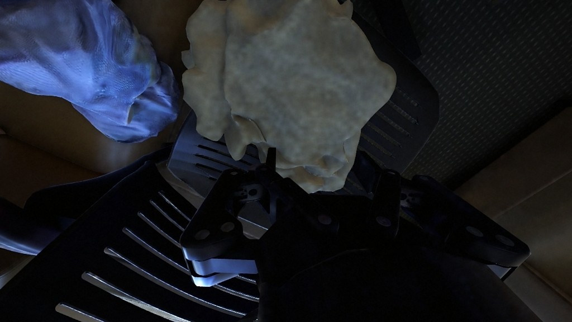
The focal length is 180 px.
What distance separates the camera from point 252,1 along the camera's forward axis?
20.2 centimetres

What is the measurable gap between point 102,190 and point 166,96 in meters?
0.210

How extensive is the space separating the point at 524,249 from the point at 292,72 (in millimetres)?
223

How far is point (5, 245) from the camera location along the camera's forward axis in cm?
15.3

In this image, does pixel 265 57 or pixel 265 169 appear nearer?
pixel 265 169

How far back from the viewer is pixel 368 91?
0.734 ft

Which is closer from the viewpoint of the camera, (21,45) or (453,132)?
(21,45)

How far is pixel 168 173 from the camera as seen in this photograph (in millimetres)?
751

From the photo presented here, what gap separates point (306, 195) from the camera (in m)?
0.089

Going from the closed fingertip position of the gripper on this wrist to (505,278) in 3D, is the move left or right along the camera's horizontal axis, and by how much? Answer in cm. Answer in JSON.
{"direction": "right", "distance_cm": 6.8}

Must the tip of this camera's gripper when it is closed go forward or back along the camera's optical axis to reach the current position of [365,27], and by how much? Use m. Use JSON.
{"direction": "forward", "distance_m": 0.127}

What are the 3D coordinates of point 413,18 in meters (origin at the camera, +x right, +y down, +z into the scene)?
(0.474, -0.530, 0.674)

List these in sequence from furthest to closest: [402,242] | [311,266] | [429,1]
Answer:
[429,1] > [402,242] > [311,266]

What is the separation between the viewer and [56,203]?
0.670 feet

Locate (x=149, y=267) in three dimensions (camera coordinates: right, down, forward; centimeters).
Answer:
(-18.1, 14.2, 24.1)

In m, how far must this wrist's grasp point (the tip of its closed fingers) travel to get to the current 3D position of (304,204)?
0.097

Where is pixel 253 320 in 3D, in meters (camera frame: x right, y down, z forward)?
(-0.017, 0.081, 0.092)

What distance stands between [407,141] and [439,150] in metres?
0.759

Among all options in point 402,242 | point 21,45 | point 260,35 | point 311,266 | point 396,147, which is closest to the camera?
point 311,266

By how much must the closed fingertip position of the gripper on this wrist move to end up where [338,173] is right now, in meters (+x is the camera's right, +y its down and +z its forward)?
(0.090, 0.033, 0.230)

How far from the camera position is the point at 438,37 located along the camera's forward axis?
0.701 meters

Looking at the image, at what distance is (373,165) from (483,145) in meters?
1.209

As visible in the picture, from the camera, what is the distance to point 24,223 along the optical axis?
0.153 meters

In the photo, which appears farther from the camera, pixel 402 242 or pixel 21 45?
pixel 21 45

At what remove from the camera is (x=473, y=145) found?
909 millimetres

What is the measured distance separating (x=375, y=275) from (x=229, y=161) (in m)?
0.421

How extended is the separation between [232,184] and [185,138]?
1.063ft
